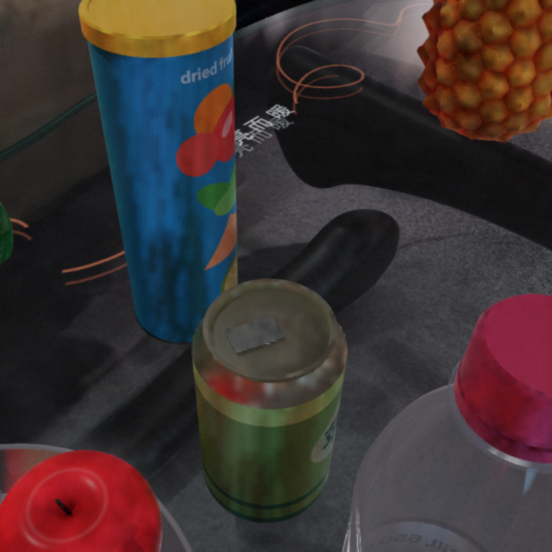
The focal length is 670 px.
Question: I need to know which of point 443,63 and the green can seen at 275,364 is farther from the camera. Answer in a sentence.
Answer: Checking point 443,63 against the green can seen at 275,364, the farther from the camera turns out to be point 443,63.

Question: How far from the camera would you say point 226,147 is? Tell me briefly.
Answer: Looking through the camera, point 226,147 is about 13.3 in away.

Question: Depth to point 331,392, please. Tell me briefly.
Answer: The camera depth at point 331,392 is 10.8 in.

